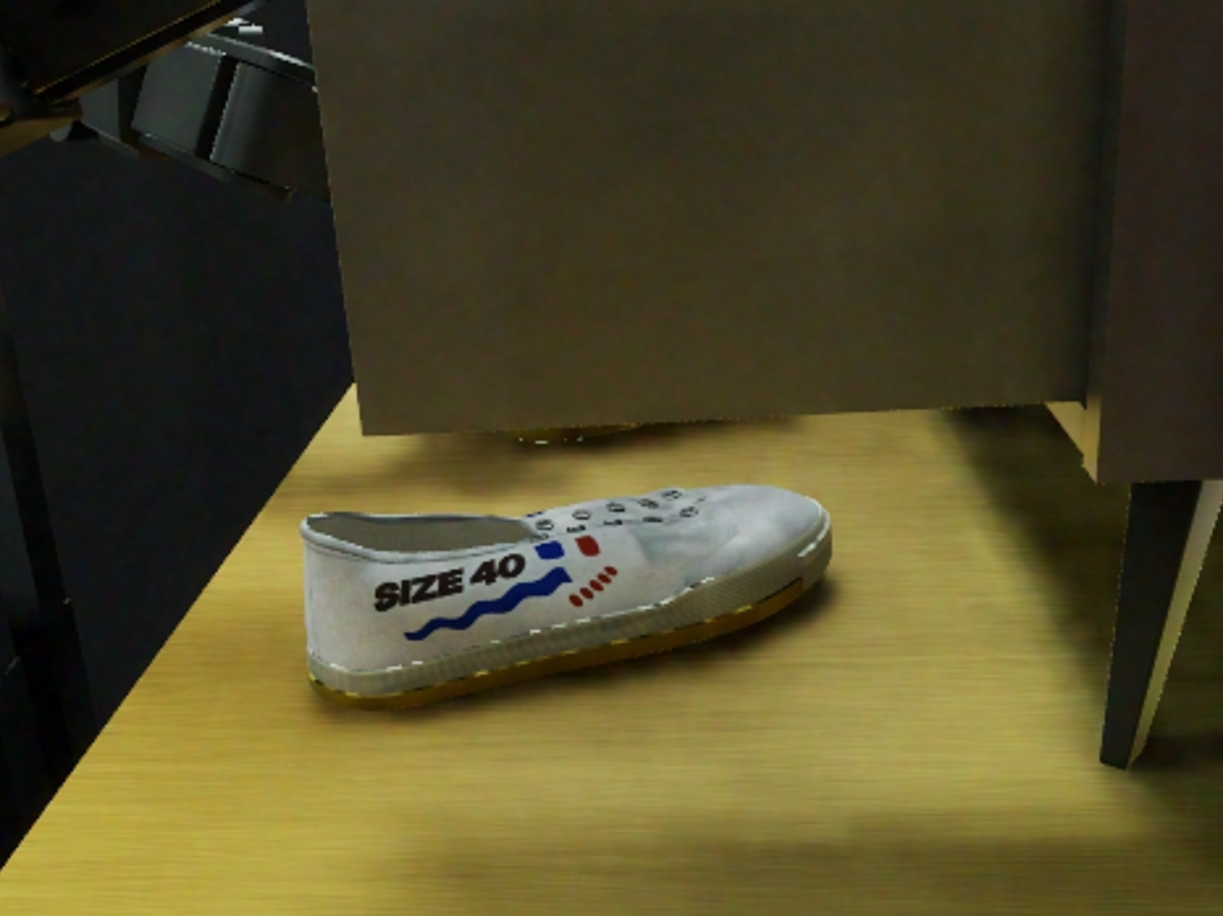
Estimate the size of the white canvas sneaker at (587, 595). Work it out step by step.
Physical size ≈ 22.8 cm
Opposite edges: (305, 615), (818, 579)
Size in the image = sqrt((818 - 305)^2 + (615 - 579)^2) = 514 px
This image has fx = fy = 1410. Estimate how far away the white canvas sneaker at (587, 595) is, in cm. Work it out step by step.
Distance from the camera = focal length * physical size / size in the image = 1410 * 22.8 / 514 = 62.5 cm
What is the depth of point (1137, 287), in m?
0.427
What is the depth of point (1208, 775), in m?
0.497
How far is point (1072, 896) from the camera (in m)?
0.443
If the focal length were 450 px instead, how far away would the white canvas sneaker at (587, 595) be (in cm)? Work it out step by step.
Distance from the camera = focal length * physical size / size in the image = 450 * 22.8 / 514 = 20.0 cm
